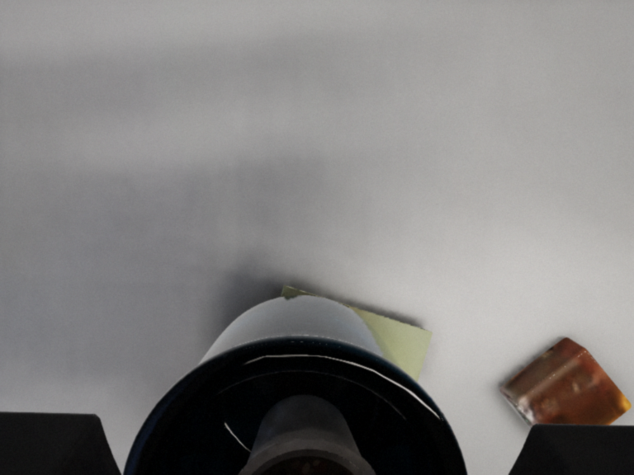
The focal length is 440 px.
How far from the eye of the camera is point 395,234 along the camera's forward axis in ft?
0.754

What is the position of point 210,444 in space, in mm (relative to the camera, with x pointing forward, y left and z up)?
(188, 46, -90)

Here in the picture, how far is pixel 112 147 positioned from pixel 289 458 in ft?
0.575

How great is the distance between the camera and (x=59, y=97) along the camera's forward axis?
221mm

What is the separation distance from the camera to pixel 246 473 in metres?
0.130

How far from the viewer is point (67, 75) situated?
220 mm

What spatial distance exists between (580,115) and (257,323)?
19.8 cm

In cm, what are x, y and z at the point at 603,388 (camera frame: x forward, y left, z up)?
(22.4, -14.7, -7.8)

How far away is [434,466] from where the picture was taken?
0.422 ft

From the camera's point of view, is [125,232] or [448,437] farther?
[125,232]

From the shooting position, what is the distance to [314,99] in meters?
0.224

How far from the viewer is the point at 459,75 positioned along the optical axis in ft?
0.739

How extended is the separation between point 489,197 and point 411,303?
7.0cm

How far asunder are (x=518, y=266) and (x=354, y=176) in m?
0.100

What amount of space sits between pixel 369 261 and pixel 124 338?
0.136m

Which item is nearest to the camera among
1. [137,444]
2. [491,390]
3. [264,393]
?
[137,444]

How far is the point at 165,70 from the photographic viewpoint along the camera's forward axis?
8.72 inches

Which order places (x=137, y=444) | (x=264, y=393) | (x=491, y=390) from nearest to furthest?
1. (x=137, y=444)
2. (x=264, y=393)
3. (x=491, y=390)

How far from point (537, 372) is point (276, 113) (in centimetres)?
19.1

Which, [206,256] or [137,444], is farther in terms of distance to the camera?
[206,256]

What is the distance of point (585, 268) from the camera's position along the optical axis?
0.234 meters

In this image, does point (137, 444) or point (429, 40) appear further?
point (429, 40)

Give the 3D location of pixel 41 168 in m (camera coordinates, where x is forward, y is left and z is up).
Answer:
(0.223, 0.141, 0.035)
